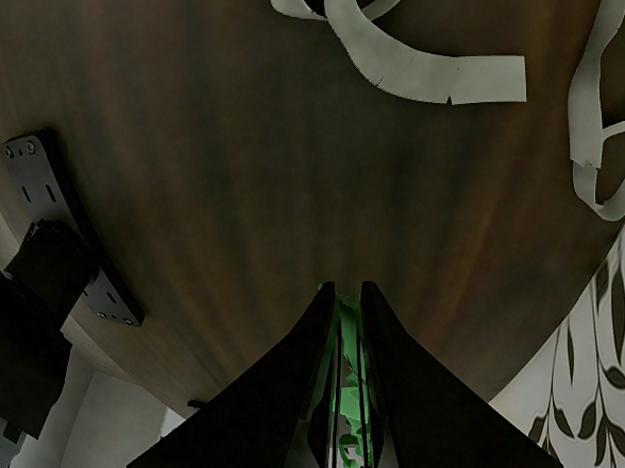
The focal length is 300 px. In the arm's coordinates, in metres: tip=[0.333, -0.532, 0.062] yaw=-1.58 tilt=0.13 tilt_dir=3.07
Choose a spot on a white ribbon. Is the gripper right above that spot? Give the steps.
White ribbon: at (374, 52)
Going straight down, the gripper lands at: (346, 183)
Gap right in the image ≈ 0.011 m
Gap up in the image ≈ 0.070 m
Image right, in the arm's axes = (cos(yaw), sin(yaw)) = (cos(-1.58), sin(-1.58)) = (-0.009, -1.000)
Image up, in the arm's axes = (-sin(yaw), cos(yaw)) = (1.000, -0.009)
Move = gap right × image right + gap up × image up = 0.011 × (-0.009, -1.000) + 0.070 × (1.000, -0.009) = (0.070, -0.012) m
Goal = tip + move = (0.333, -0.532) + (0.070, -0.012) = (0.403, -0.544) m
Distance to move = √(0.070² + (-0.012)²) = 0.071 m
Lined up (within 0.02 m)? 0.071 ≥ 0.02, so no
